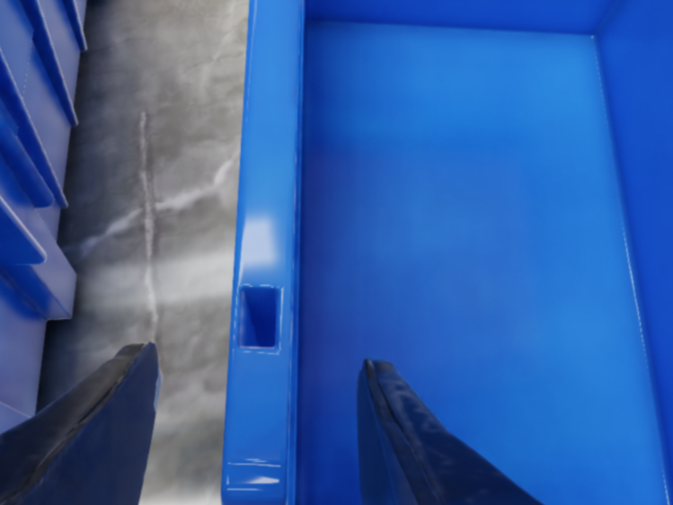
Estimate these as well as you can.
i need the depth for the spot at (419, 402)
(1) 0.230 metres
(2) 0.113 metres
2
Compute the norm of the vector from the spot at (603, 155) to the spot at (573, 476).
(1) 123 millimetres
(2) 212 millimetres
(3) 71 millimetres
1
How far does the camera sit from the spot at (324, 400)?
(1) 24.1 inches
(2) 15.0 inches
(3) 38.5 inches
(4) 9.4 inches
4
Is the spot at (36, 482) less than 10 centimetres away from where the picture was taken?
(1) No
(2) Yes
2
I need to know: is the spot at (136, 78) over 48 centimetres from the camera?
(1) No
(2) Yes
1
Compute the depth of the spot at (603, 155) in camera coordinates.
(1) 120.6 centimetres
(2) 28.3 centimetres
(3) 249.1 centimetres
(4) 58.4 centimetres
2
